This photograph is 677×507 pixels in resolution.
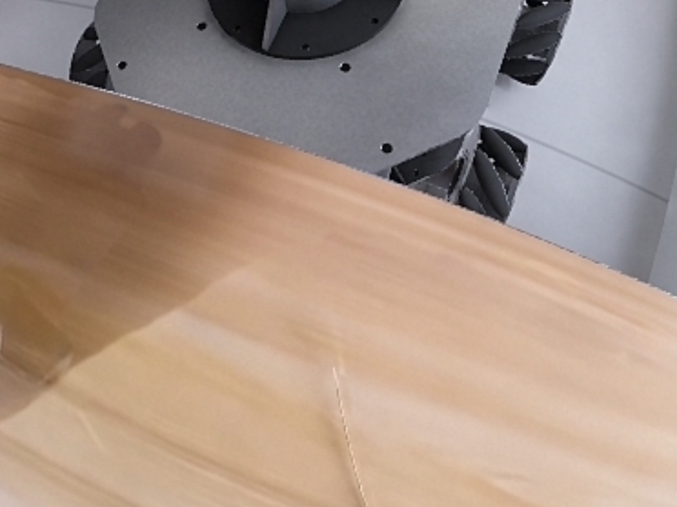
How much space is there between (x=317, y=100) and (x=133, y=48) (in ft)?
0.812

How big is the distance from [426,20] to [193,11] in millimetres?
285

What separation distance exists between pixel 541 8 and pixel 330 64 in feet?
1.236

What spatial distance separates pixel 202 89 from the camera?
0.606 metres

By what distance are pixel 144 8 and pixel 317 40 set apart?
0.236 m

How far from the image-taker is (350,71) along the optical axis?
1.978 ft

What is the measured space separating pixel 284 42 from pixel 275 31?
0.058ft

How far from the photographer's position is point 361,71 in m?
0.602

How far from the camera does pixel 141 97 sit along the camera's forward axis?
1.996ft

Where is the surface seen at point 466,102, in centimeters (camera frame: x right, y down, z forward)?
(14.5, -17.4, 59.5)

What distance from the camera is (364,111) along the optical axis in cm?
59.7

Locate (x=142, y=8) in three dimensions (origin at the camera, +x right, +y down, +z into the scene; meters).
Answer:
(-0.251, -0.319, 0.623)

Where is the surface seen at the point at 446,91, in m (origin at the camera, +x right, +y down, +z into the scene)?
(0.123, -0.186, 0.597)

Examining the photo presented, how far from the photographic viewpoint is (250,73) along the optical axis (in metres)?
0.606

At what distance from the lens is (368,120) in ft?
1.953

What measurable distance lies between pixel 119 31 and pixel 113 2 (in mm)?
51

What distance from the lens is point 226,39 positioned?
2.011 ft

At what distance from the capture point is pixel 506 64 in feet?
2.693
